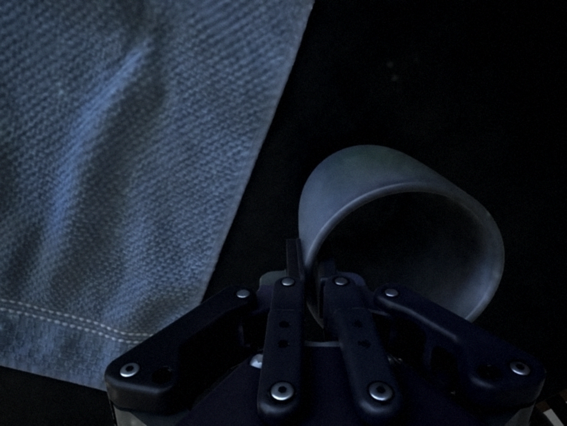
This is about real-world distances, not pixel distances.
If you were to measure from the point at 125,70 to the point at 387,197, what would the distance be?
7.11 inches

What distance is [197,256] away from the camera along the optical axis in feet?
0.980

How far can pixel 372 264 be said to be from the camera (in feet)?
0.857

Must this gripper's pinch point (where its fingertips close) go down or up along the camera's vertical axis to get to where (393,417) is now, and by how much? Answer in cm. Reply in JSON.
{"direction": "down", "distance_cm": 2.8}

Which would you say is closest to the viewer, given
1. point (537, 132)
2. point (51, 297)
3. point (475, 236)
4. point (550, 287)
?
point (475, 236)

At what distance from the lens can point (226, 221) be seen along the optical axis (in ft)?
0.947

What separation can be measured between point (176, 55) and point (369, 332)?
0.196 m

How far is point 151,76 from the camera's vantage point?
0.245 metres

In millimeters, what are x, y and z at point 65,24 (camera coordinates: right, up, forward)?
(-124, 107, 234)

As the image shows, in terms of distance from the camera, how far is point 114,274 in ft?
0.987

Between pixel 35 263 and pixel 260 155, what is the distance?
17.8 centimetres

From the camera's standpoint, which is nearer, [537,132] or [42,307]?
[537,132]

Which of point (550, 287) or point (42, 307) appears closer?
point (42, 307)

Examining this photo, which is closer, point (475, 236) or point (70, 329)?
point (475, 236)

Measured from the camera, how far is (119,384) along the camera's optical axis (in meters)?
0.114

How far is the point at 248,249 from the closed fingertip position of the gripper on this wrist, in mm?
105

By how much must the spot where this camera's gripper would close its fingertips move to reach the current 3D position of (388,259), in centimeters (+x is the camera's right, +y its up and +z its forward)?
(5.4, -0.8, 5.6)

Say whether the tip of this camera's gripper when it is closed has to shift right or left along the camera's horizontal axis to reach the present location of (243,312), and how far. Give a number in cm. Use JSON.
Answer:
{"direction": "left", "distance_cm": 2.6}

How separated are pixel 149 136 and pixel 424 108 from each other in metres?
0.178

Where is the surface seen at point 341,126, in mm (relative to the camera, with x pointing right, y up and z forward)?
(38, 57, 270)

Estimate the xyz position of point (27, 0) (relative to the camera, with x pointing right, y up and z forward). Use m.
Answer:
(-0.142, 0.118, 0.229)

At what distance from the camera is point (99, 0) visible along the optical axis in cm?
22.5

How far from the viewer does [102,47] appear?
0.240m

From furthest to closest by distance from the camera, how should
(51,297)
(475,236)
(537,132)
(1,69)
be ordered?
1. (51,297)
2. (537,132)
3. (1,69)
4. (475,236)

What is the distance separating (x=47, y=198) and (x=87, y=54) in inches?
3.89

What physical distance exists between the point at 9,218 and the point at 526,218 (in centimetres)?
36.6

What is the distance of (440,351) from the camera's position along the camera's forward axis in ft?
0.467
